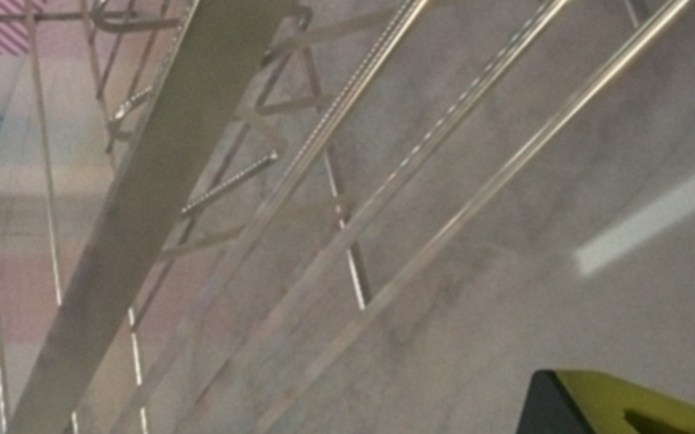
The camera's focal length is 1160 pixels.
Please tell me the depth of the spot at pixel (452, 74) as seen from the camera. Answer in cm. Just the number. 31.1
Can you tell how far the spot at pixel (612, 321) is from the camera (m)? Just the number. 0.253
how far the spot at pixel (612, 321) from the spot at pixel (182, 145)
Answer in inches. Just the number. 4.5
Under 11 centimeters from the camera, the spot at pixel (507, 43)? no
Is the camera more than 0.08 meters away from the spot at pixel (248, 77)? yes
